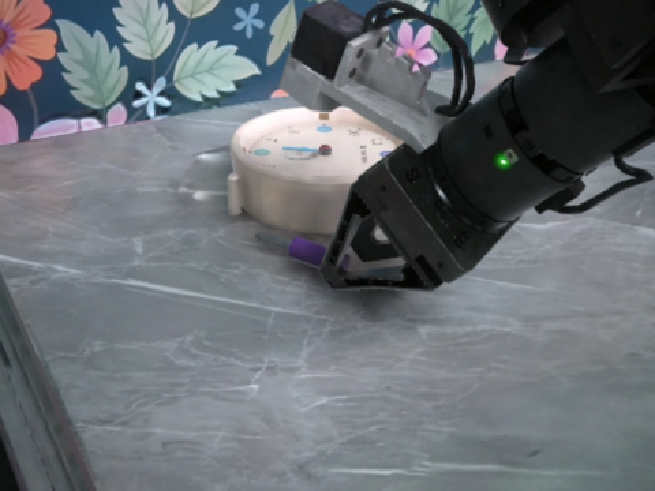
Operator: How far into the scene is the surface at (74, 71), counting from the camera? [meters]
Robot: 0.724 m
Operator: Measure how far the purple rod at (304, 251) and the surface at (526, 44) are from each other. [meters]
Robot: 0.176 m
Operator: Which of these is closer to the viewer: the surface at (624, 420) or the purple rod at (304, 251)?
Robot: The surface at (624, 420)
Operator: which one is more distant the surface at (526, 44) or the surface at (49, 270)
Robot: The surface at (49, 270)
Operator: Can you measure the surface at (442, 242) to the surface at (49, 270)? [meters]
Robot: 0.239 m
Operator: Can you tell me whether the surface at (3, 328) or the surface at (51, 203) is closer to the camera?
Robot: The surface at (3, 328)
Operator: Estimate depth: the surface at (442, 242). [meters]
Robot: 0.424 m
